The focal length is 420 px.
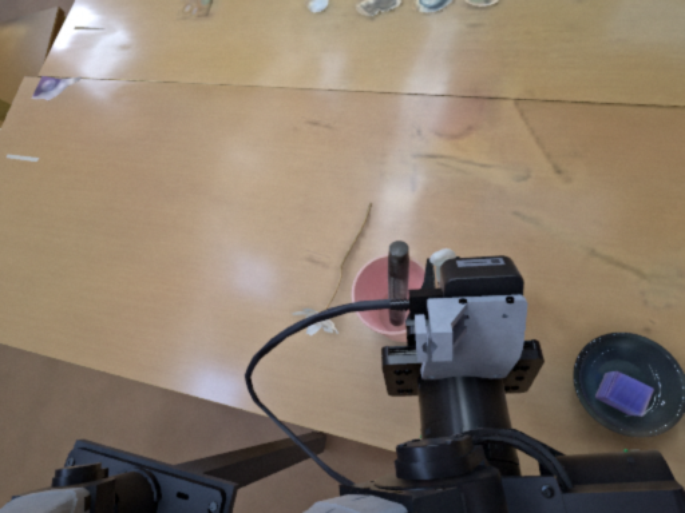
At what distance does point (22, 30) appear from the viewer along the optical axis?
1229mm

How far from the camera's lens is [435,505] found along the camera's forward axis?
15.7 cm

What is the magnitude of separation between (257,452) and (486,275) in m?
0.65

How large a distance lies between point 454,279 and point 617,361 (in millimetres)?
286

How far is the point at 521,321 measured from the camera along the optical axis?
0.741 feet

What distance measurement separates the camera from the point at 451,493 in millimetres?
162

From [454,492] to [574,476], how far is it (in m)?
0.09

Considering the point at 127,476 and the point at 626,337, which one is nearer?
the point at 626,337

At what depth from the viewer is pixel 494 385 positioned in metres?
0.27

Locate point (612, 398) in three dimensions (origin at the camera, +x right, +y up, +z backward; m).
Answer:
(0.238, -0.126, -0.372)

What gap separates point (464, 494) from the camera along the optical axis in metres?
0.17

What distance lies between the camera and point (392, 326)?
0.47 meters

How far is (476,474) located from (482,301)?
84 mm

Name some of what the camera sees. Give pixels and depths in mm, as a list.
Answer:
- dark marker (399,289): 403 mm
- purple block (610,388): 374 mm

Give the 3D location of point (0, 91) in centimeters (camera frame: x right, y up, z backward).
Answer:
(-94.1, 45.5, -115.9)

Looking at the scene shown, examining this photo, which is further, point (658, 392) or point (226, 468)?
point (226, 468)

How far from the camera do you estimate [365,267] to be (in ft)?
1.31

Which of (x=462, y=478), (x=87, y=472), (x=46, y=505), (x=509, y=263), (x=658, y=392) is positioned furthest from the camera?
(x=658, y=392)
